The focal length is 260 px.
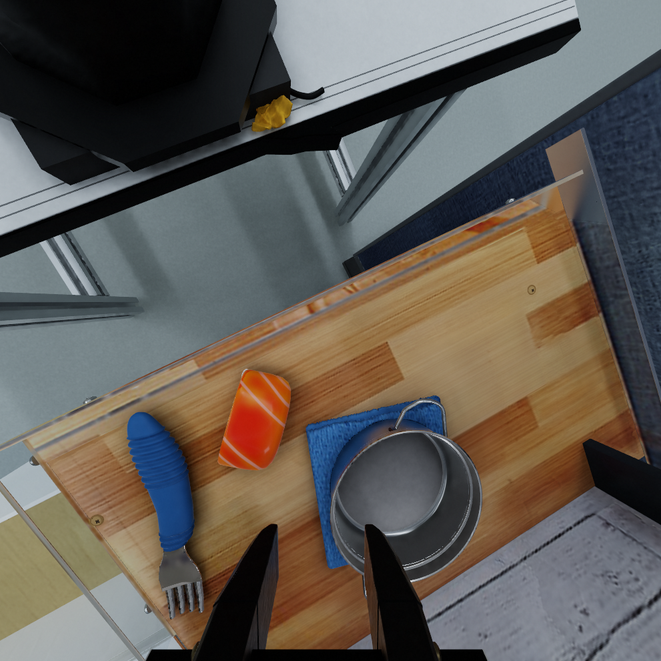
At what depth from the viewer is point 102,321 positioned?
2.093 ft

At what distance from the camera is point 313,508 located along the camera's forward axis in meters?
0.19

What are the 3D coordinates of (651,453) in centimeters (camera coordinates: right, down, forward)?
(29.3, 11.3, 24.0)

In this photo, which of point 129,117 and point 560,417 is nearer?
point 129,117

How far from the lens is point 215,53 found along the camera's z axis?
0.14 meters

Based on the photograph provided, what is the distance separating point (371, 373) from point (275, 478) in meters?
0.10

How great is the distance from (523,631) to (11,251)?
16.39 inches

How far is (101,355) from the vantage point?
64.5 cm

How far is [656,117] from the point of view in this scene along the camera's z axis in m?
0.15

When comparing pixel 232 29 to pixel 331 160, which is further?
pixel 331 160

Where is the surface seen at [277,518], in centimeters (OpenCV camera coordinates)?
(-3.8, 13.6, 18.8)

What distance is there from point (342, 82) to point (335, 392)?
206mm

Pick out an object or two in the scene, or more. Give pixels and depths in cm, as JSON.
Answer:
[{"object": "silver metal pot", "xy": [413, 483], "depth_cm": 19.6}, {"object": "fork", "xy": [172, 516], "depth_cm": 16.0}]

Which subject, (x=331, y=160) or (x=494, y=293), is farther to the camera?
(x=331, y=160)

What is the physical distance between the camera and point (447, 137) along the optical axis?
750mm

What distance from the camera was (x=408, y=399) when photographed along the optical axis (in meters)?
0.20

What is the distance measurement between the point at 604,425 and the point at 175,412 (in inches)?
13.90

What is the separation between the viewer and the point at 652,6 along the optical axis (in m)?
0.83
